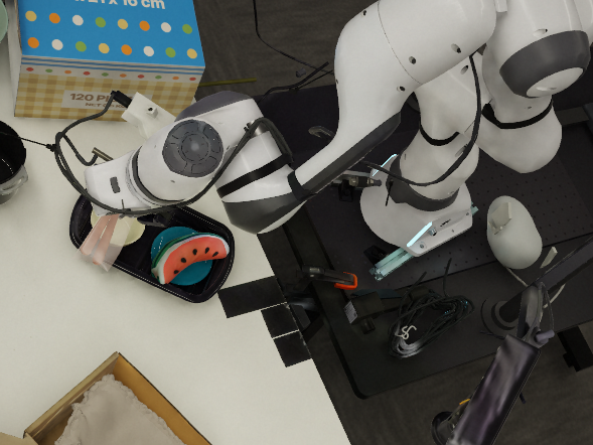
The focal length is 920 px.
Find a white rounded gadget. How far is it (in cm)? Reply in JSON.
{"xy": [522, 238], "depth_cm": 167.2}
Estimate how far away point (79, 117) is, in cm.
151.3
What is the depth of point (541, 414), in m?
2.526
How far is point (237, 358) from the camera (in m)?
1.428
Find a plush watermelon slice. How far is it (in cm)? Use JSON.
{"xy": [177, 260], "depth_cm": 141.1}
